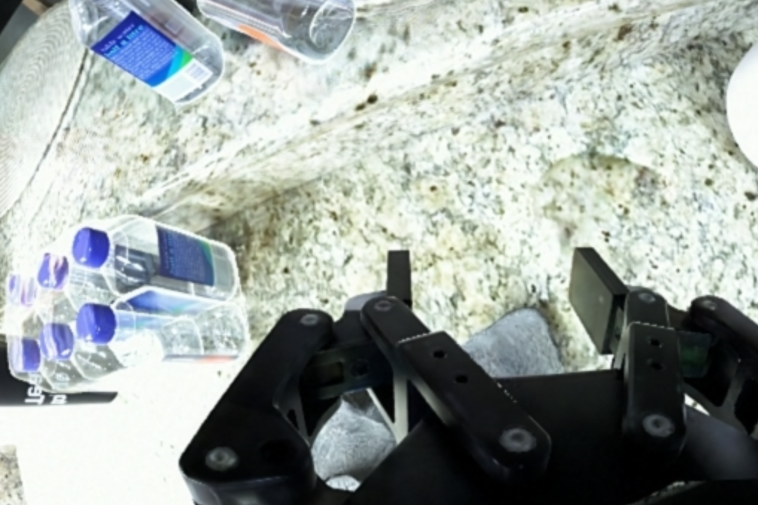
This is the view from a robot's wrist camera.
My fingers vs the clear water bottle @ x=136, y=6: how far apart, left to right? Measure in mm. left: 218 mm
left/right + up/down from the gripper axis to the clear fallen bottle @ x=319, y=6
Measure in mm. left: 88 mm, up: 111 mm
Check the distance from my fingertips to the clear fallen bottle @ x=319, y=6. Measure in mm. 230 mm
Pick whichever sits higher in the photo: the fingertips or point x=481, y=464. the fingertips
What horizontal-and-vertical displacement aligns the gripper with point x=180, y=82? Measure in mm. left: 216 mm, up: 65 mm
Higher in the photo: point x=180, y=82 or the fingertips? point x=180, y=82
